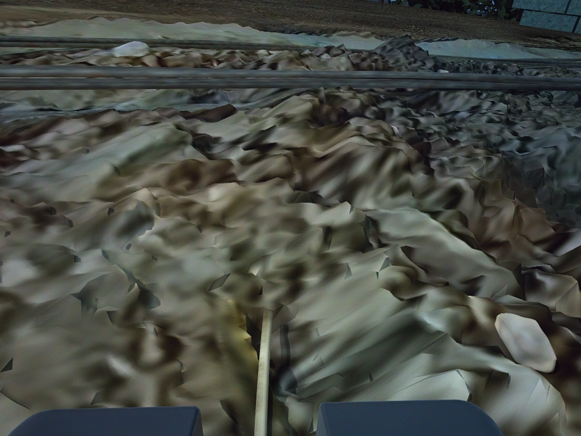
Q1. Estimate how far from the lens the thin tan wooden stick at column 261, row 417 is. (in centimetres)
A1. The thin tan wooden stick at column 261, row 417 lies at roughly 16.1 centimetres from the camera.

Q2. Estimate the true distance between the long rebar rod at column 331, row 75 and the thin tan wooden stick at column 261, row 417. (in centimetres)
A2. Taking depth into account, the long rebar rod at column 331, row 75 and the thin tan wooden stick at column 261, row 417 are 39.8 centimetres apart.

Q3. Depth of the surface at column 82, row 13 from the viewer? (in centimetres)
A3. The camera is separated from the surface at column 82, row 13 by 116.3 centimetres.

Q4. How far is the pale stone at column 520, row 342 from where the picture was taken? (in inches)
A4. The depth of the pale stone at column 520, row 342 is 6.7 inches.

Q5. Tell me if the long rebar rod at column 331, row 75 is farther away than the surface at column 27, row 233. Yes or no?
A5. Yes

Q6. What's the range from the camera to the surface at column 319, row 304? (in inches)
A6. In camera coordinates, the surface at column 319, row 304 has a depth of 8.8 inches.

